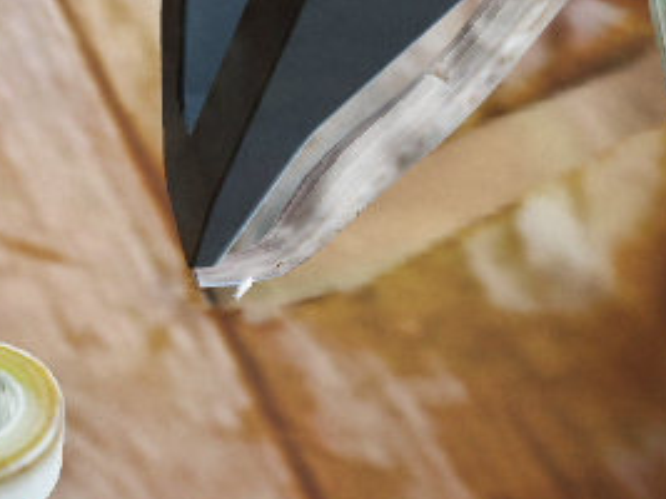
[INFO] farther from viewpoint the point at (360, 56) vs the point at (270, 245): point at (270, 245)
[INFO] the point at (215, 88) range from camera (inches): 18.0
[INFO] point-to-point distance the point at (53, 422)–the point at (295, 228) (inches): 1.7
